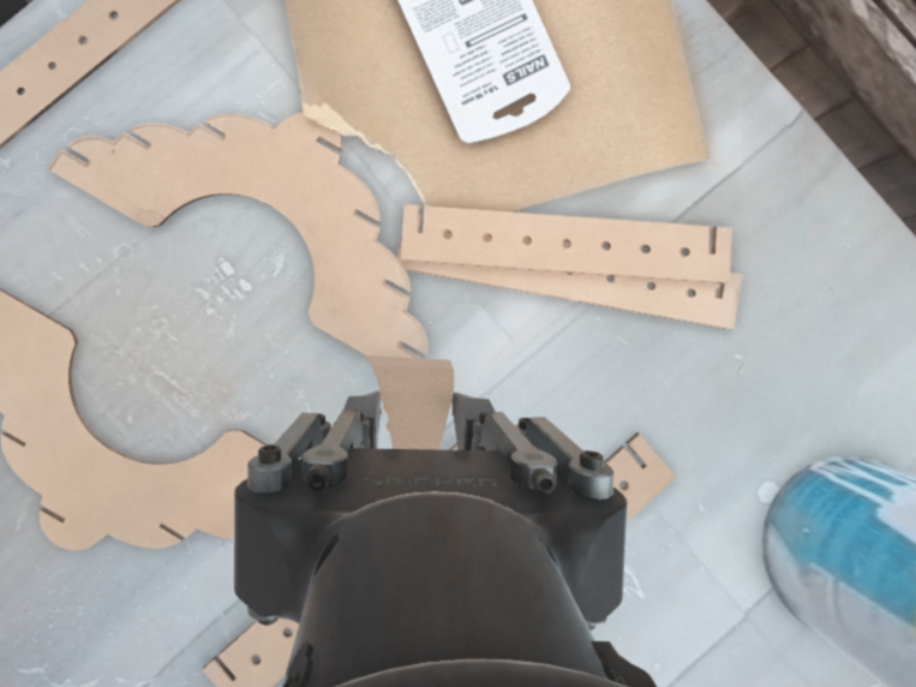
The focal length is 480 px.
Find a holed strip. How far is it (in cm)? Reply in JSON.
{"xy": [11, 112], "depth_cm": 28.7}
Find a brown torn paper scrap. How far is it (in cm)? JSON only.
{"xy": [429, 381], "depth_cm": 21.9}
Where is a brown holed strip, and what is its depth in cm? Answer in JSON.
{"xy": [626, 296], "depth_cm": 28.6}
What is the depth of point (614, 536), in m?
0.106
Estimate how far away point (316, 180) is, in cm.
28.6
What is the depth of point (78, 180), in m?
0.286
